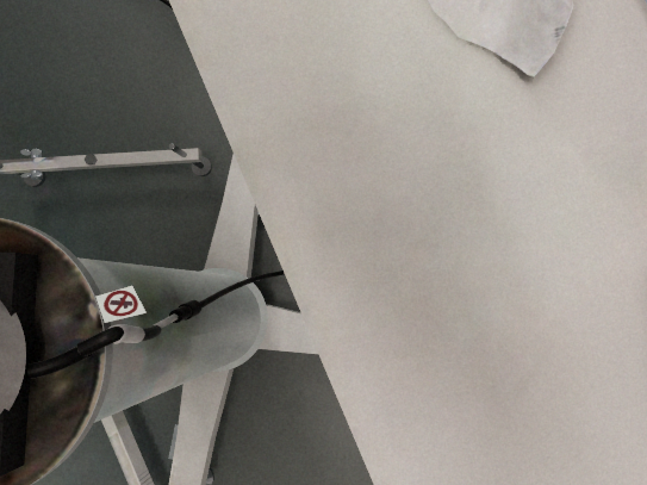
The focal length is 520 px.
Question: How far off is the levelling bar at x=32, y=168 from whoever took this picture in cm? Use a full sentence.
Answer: In this image, the depth of the levelling bar at x=32, y=168 is roughly 117 centimeters.

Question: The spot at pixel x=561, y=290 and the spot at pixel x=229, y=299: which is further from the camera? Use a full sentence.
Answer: Of the spot at pixel x=561, y=290 and the spot at pixel x=229, y=299, the more remote from the camera is the spot at pixel x=229, y=299.

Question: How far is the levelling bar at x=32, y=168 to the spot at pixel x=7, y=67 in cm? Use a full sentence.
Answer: Taking depth into account, the levelling bar at x=32, y=168 and the spot at pixel x=7, y=67 are 32 centimeters apart.

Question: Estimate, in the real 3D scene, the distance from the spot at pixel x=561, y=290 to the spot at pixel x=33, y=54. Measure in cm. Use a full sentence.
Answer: In the real scene, the spot at pixel x=561, y=290 and the spot at pixel x=33, y=54 are separated by 134 centimeters, point to point.

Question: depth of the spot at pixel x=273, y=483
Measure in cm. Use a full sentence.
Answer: The camera is separated from the spot at pixel x=273, y=483 by 115 centimeters.

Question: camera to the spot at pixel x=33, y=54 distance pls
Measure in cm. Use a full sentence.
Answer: Seen from the camera, the spot at pixel x=33, y=54 lies at a depth of 132 centimeters.

